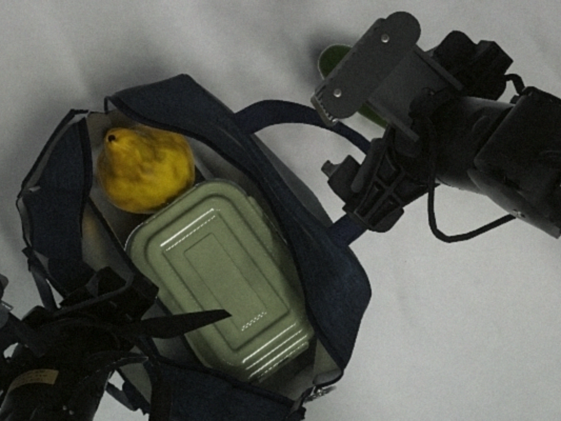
I want to know how far point (220, 6) is from point (291, 332). Use metres. A rough figure will do. Digits only.
0.3
Looking at this photo, what's the depth of point (220, 6)? Use metres. A rough figure will do. Digits only.
1.5
Please compute the straight-line distance between point (341, 240) and point (432, 305). Use metres. A rough figure will do. Digits only.
0.2
distance from camera to point (291, 332)? Use metres. A rough figure will do. Digits only.
1.4
Guess how far point (432, 305) is from the lens. Use metres. A rough figure will do. Digits only.
1.5
distance camera point (154, 241)
Use metres. A rough figure will do. Digits only.
1.4
What's the distance from my viewpoint to point (341, 240)? Use metres. A rough figure will do. Digits only.
1.3
How far away does point (300, 328) sit from the point where this was shot? Use metres. A rough figure will do. Digits only.
1.4
